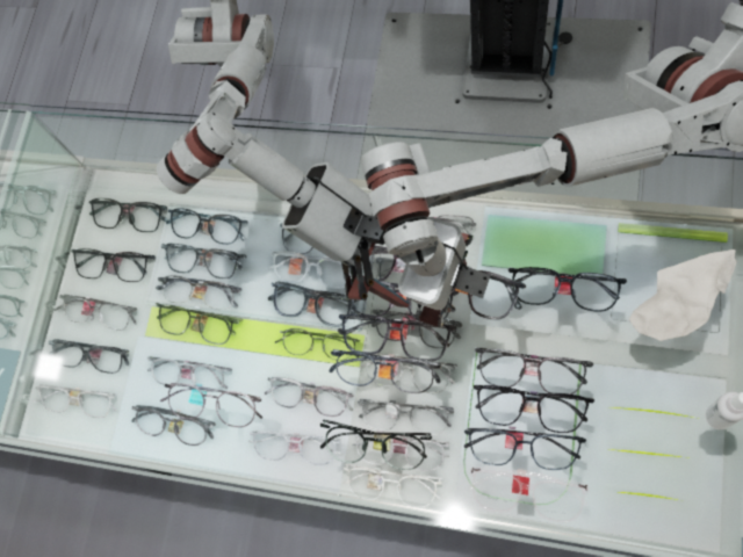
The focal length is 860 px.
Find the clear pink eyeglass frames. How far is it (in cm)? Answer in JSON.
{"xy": [500, 491], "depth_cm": 103.8}
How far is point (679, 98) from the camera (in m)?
0.84
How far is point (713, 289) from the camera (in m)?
1.08
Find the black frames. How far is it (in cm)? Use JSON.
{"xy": [432, 342], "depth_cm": 111.9}
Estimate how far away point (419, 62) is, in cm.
185.7
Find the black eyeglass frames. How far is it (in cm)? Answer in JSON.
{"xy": [568, 417], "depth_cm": 105.2}
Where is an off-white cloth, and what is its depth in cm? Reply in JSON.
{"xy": [687, 286], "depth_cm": 108.9}
